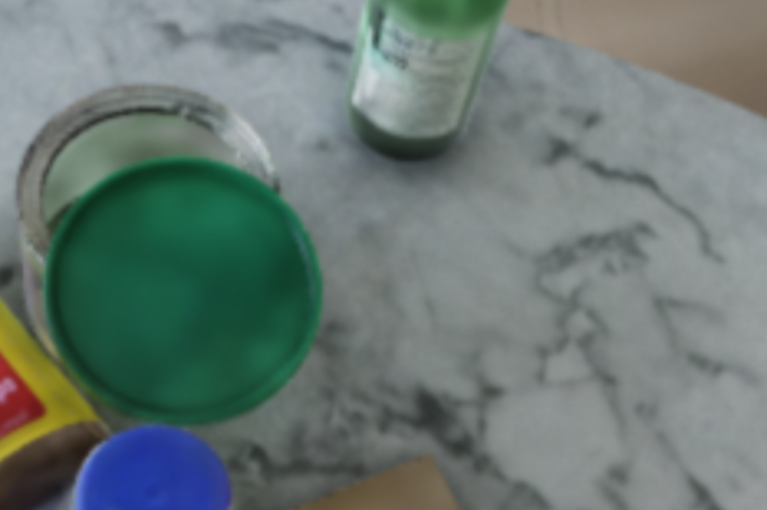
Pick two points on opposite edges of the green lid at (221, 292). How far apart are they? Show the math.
Real size ≈ 8.6 cm
Opposite edges: (43, 292), (321, 292)
Size in the image = 321 − 43 = 278 px
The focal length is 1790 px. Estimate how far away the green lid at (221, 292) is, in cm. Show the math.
Depth = focal length × real size / size in the image = 1790 × 8.6 / 278 = 55.4 cm
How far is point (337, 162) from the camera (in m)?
0.677
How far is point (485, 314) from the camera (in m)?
0.651
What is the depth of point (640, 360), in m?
0.651
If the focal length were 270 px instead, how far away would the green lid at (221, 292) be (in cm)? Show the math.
Depth = focal length × real size / size in the image = 270 × 8.6 / 278 = 8.4 cm
